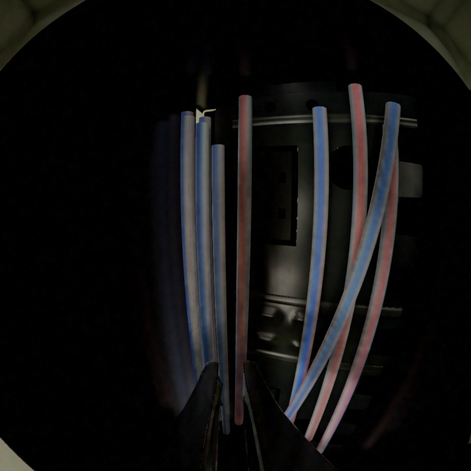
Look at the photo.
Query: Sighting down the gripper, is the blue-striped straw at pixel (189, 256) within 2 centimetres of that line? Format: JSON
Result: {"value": false}
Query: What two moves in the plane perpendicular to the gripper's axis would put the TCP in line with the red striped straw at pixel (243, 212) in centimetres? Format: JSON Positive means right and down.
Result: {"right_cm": 0.6, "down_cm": -6.0}
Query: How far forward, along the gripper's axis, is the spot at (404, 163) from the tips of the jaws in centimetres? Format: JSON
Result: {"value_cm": 1.2}
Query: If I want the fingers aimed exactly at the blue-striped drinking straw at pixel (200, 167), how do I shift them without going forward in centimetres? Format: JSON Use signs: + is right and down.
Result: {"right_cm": -1.2, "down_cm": -7.8}
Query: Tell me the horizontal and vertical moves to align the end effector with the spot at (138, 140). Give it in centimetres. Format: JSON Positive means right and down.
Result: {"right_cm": -3.0, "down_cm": -9.0}
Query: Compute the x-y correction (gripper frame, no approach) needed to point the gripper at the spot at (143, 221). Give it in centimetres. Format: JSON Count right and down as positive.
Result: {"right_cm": -3.0, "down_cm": -6.2}
